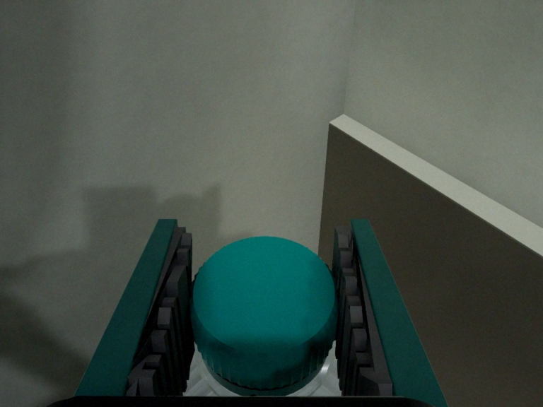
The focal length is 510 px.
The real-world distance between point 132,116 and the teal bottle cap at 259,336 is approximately 145 millimeters.
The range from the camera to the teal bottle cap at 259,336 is 97 millimeters.
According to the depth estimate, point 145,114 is 219 millimeters from the camera.
